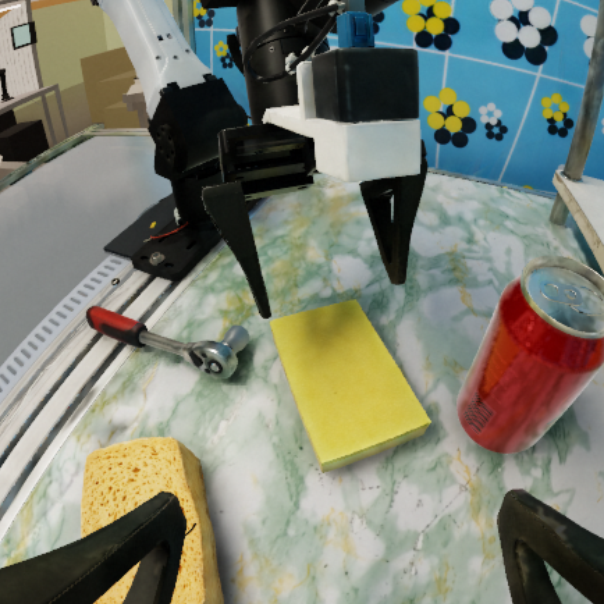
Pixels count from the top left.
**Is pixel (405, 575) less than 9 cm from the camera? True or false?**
False

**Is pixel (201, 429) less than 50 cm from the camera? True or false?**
True

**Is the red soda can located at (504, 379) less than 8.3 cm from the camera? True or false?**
False

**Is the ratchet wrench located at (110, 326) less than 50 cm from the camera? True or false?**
True

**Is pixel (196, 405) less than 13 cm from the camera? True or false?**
False

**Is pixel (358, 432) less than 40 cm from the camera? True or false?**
True

